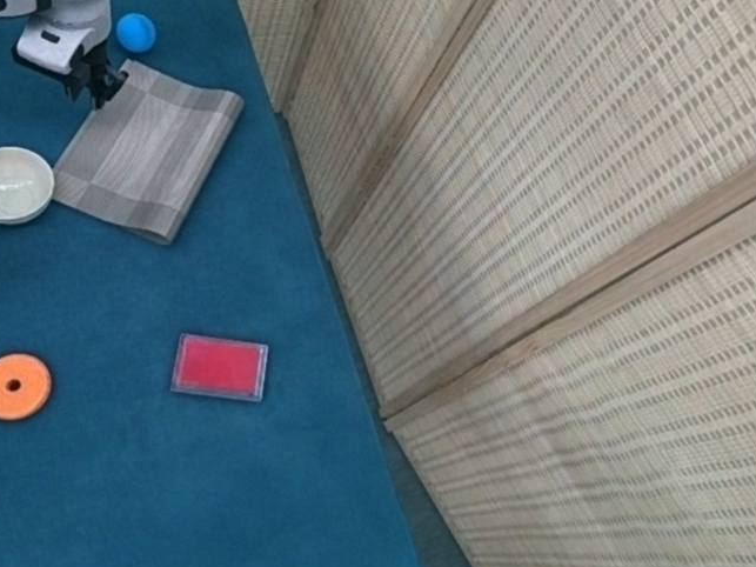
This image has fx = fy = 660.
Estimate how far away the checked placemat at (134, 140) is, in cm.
112.5
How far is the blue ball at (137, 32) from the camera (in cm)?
108.3
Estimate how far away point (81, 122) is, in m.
1.079
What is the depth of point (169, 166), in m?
1.065
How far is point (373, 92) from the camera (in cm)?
146.3
